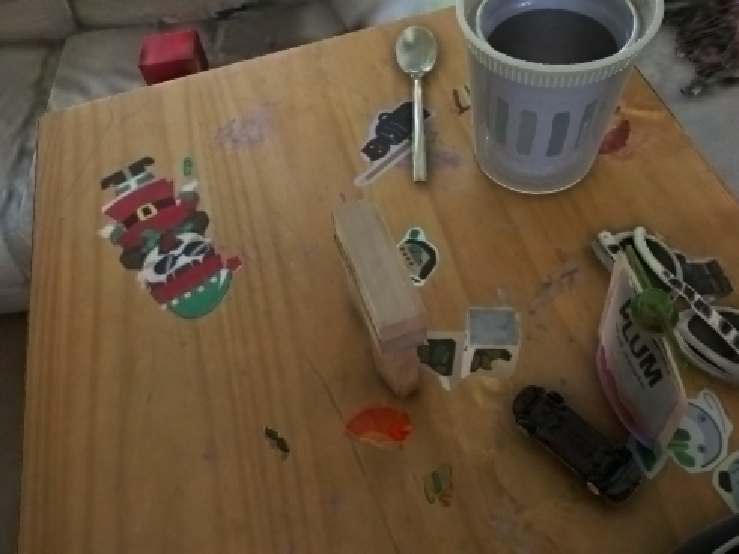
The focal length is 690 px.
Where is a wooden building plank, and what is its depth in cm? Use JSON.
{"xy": [377, 273], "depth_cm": 34.5}
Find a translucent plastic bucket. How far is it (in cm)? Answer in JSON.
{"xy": [515, 140], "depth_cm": 45.5}
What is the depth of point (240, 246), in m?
0.516
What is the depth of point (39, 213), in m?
0.569
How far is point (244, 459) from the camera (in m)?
0.421
